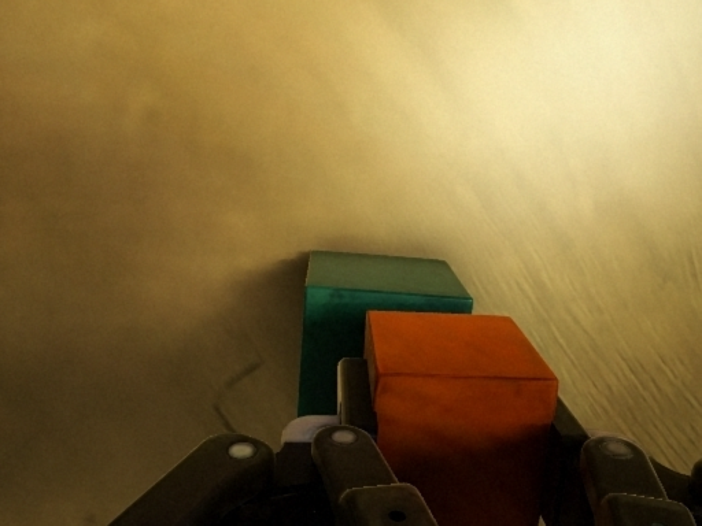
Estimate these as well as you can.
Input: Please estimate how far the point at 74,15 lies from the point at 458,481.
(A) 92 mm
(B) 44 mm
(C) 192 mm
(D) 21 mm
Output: C
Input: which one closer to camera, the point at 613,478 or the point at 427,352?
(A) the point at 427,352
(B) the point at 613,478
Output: B
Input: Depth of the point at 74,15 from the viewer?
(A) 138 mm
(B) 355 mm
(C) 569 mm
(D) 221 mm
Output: D
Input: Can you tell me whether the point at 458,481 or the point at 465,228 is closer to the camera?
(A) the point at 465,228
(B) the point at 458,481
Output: B
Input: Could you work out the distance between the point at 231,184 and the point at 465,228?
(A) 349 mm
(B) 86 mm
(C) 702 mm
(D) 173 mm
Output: B
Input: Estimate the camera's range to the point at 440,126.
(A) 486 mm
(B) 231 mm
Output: B
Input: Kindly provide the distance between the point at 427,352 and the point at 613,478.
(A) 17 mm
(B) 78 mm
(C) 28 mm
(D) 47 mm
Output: D
